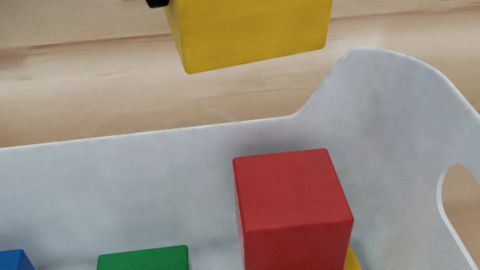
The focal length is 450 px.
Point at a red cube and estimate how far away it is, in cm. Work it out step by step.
Pixel: (272, 207)
Edge pixels: (237, 225), (350, 211)
Apparent size = √((350 - 237)² + (225 - 211)²) = 114 px
Physical size ≈ 3.1 cm
Depth = focal length · physical size / apparent size = 450 · 3.1 / 114 = 12.2 cm
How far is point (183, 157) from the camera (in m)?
0.159
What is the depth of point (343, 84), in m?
0.149
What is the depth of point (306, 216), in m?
0.120
